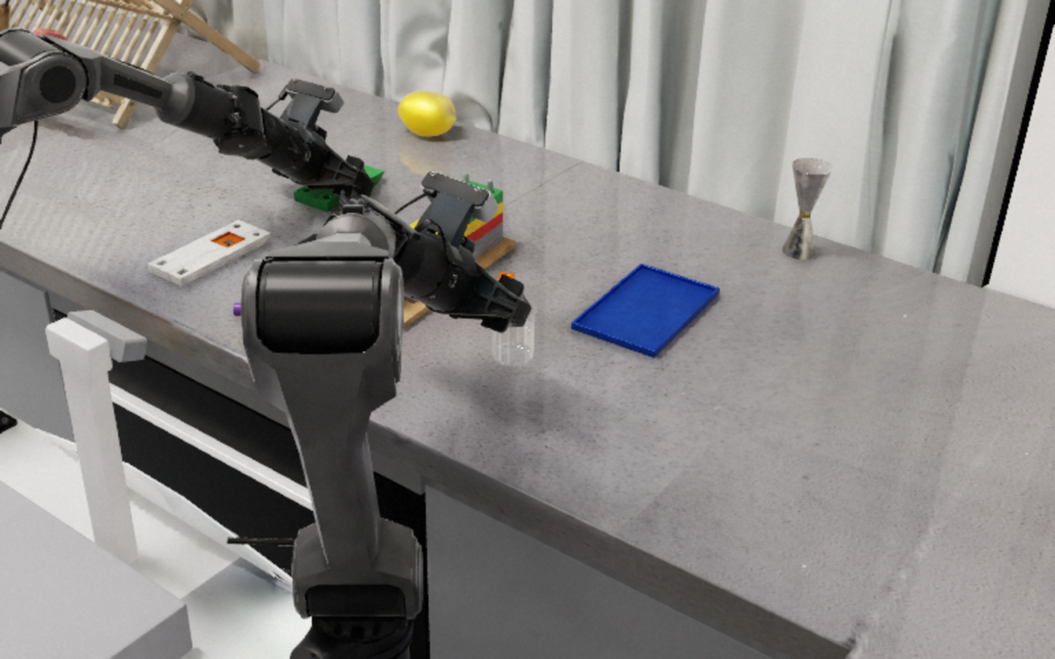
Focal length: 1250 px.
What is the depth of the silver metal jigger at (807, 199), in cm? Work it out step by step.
True size ≈ 12.1 cm
Edge pixels: (800, 259), (813, 157)
Size in the image = sqrt((813 - 800)^2 + (259 - 157)^2) = 103 px
Depth = focal length * true size / size in the image = 1250 * 12.1 / 103 = 146.8 cm
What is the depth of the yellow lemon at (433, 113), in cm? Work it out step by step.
True size ≈ 8.1 cm
Edge pixels: (398, 113), (454, 113)
Size in the image = 454 - 398 = 56 px
Depth = focal length * true size / size in the image = 1250 * 8.1 / 56 = 180.8 cm
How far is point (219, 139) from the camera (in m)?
1.417
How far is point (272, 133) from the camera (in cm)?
145.3
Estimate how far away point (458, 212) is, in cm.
112.5
